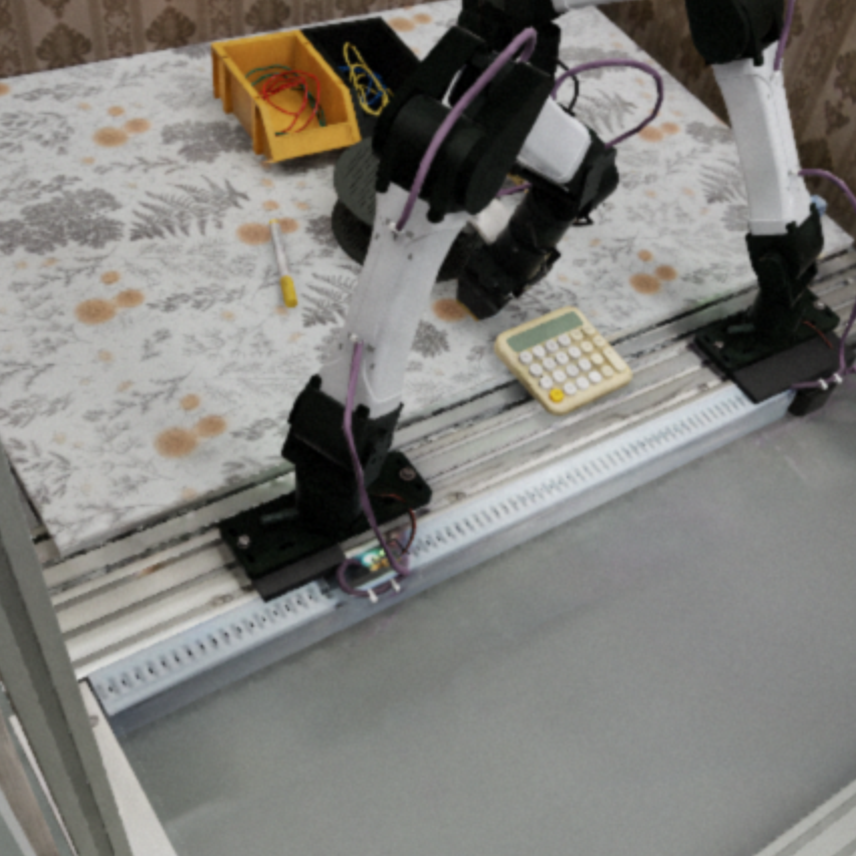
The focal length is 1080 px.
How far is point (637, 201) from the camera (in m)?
1.47
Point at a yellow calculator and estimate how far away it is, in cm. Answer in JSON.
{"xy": [539, 356], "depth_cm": 123.2}
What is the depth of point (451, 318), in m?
1.27
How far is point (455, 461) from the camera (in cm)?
114.5
